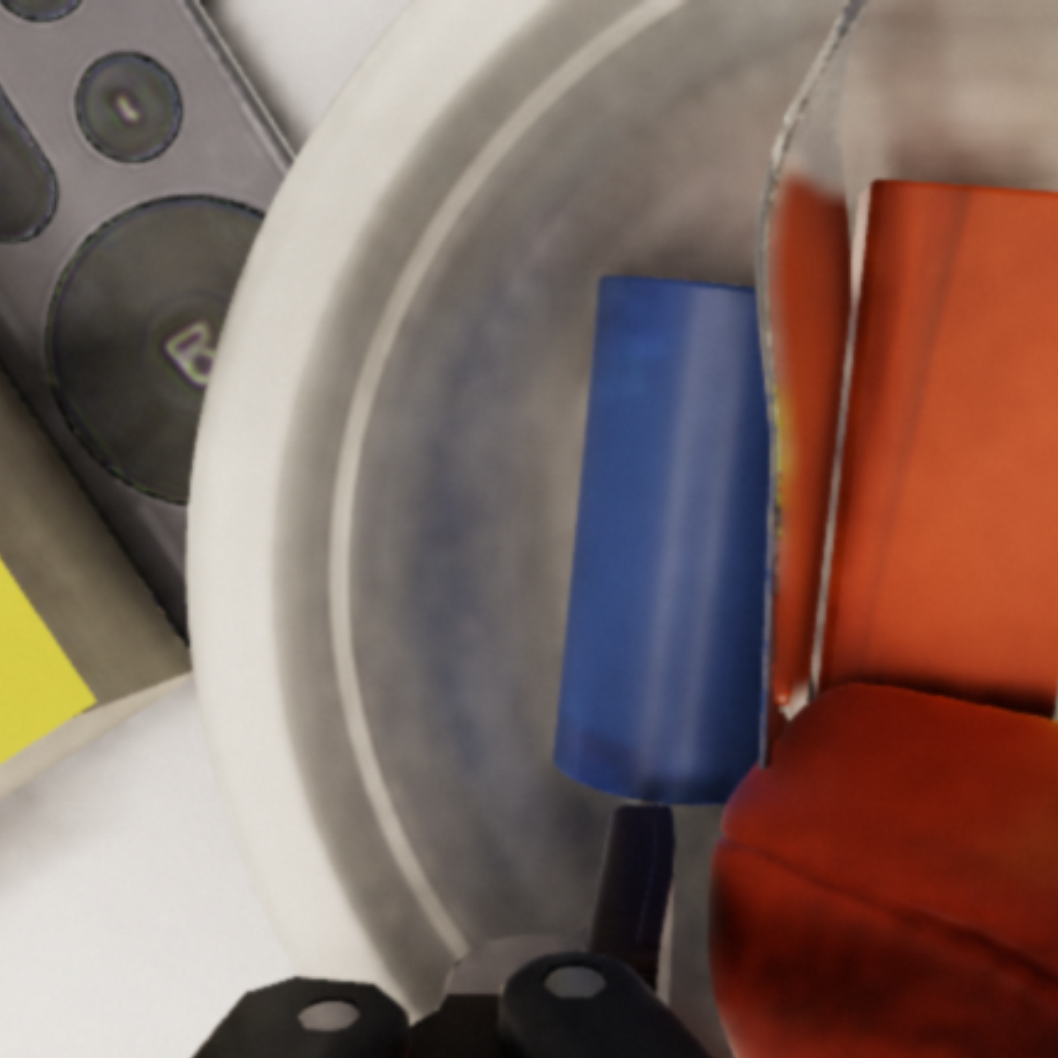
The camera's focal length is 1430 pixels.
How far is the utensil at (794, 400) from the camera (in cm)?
13.6
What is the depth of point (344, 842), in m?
0.141
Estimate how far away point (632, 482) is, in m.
0.162
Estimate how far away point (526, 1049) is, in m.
0.107
